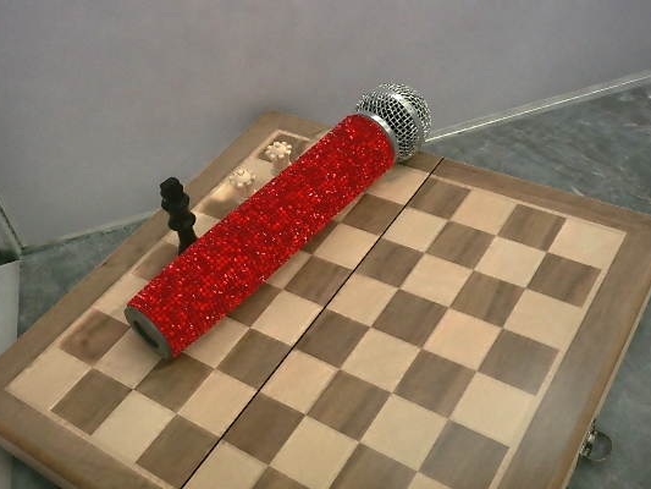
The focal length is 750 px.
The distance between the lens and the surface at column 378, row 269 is 422 mm.
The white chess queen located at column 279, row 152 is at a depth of 443 mm.
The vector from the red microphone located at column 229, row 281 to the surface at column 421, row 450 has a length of 130 mm.
